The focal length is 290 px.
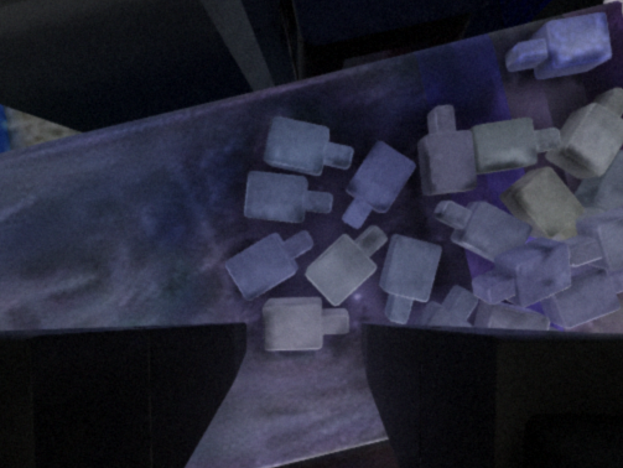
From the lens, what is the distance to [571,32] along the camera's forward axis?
9.6cm

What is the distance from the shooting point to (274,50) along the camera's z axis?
2.915 feet

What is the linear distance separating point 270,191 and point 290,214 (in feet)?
0.037

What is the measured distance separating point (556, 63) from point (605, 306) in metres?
0.089

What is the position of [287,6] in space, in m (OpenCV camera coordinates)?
(-0.060, -0.625, 0.774)

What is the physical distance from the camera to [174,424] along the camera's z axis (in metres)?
0.065

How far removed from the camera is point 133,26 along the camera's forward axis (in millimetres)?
143

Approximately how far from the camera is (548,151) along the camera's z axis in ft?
0.351

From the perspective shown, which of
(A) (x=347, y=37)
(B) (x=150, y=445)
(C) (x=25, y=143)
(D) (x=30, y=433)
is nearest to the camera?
(D) (x=30, y=433)

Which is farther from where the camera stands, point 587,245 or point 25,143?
point 25,143

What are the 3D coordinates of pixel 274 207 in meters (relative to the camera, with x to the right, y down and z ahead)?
(-0.013, -0.010, 0.107)

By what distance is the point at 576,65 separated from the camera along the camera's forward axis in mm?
97

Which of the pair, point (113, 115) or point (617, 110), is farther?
point (113, 115)

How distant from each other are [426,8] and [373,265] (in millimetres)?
500

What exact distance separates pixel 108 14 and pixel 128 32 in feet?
0.044

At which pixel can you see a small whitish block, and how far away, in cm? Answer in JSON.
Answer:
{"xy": [326, 269], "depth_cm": 10.6}

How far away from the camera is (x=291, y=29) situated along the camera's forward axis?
2.891 ft

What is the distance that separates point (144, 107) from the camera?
221 mm
